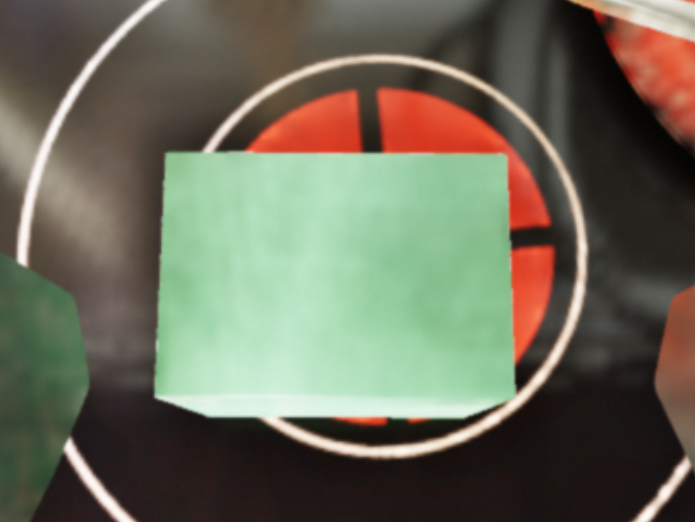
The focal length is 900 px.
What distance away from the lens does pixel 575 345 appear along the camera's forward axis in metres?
0.131

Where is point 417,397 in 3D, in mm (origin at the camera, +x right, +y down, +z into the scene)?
(7, 14, 92)

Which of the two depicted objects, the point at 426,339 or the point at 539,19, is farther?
the point at 539,19

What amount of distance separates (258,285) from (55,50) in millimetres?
69

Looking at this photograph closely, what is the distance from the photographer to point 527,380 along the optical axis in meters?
0.130

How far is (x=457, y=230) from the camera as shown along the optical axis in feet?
0.313

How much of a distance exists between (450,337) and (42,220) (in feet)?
0.236

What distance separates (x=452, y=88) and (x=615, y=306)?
1.63 inches

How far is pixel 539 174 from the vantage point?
137mm

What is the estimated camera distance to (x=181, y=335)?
93mm

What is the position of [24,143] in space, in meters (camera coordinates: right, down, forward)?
(-0.049, -0.018, 0.138)

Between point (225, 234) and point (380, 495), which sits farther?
point (380, 495)

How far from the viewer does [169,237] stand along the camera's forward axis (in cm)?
9.5

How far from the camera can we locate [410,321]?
0.306 ft

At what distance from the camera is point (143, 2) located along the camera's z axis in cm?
14.3

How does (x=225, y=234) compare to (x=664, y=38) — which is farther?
(x=664, y=38)

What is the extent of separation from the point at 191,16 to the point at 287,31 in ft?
0.051
